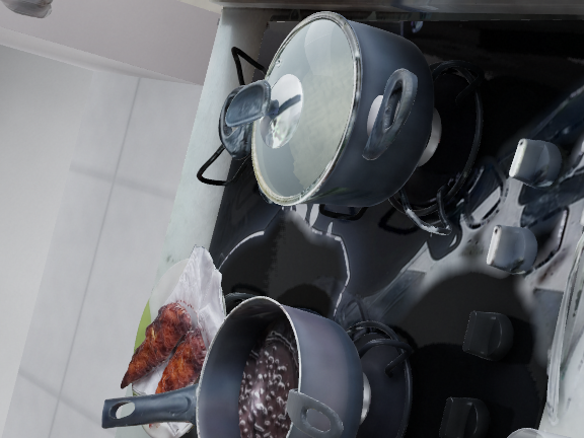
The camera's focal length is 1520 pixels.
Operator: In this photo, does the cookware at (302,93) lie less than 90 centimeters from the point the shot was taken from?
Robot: nope
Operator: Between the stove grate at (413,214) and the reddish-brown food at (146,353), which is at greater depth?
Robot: the reddish-brown food
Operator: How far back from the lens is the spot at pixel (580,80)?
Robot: approximately 123 centimeters
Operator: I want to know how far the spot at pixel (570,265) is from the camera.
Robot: approximately 120 centimeters
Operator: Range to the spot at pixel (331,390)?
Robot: approximately 126 centimeters
